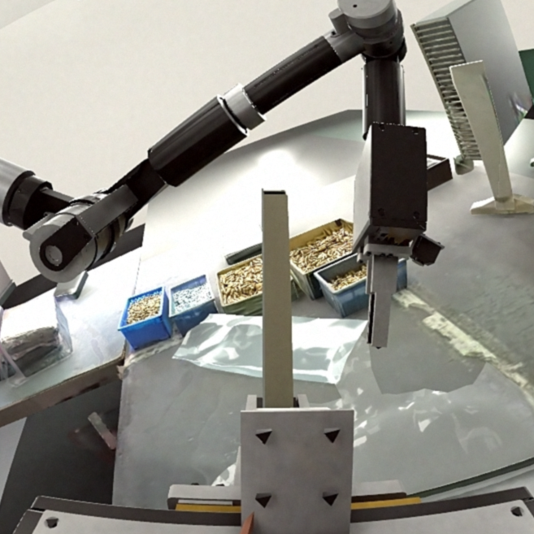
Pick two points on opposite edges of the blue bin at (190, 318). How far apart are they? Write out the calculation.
Real size: about 9.3 cm
Opposite edges: (169, 315), (214, 296)
Size in pixels = sqrt((214 - 169)^2 + (315 - 296)^2) = 49 px
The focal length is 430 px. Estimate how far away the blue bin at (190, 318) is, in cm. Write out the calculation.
Depth = focal length * real size / size in pixels = 430 * 9.3 / 49 = 81.6 cm
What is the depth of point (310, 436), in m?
0.098
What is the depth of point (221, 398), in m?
0.621
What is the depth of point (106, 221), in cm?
37.7
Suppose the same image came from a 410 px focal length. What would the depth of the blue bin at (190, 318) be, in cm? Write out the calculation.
Depth = focal length * real size / size in pixels = 410 * 9.3 / 49 = 77.8 cm
